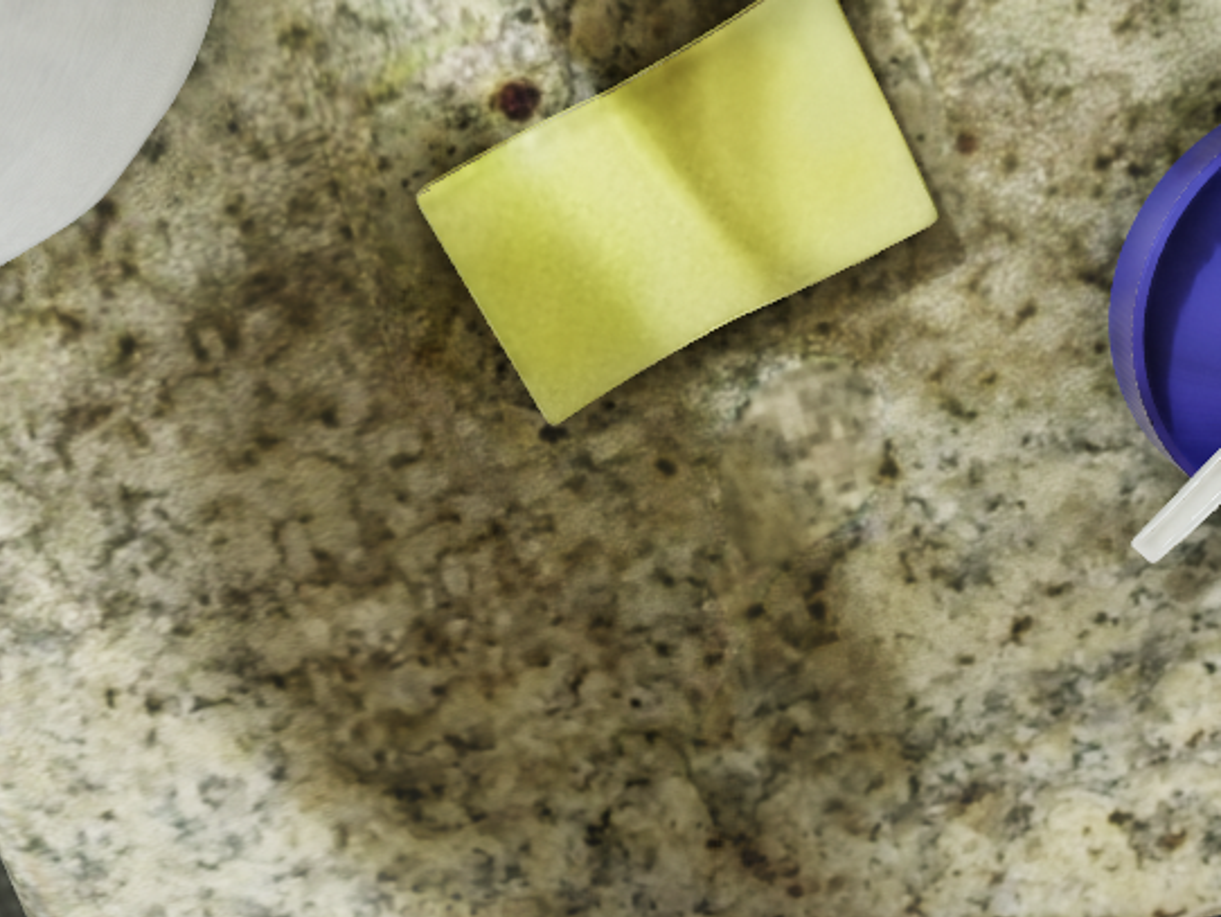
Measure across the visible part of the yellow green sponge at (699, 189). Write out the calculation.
Physical size ≈ 11.4 cm
Edge pixels: (480, 306), (882, 92)
Size in pixels = √((882 − 480)² + (306 − 92)²) = 455 px
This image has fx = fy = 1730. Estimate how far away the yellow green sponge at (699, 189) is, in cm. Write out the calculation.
Distance from the camera = focal length × physical size / size in pixels = 1730 × 11.4 / 455 = 43.3 cm
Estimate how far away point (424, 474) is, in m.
0.48
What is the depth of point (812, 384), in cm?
47.2
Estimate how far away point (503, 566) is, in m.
0.49
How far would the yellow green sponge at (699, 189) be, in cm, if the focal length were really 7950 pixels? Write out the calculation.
Distance from the camera = focal length × physical size / size in pixels = 7950 × 11.4 / 455 = 199.2 cm
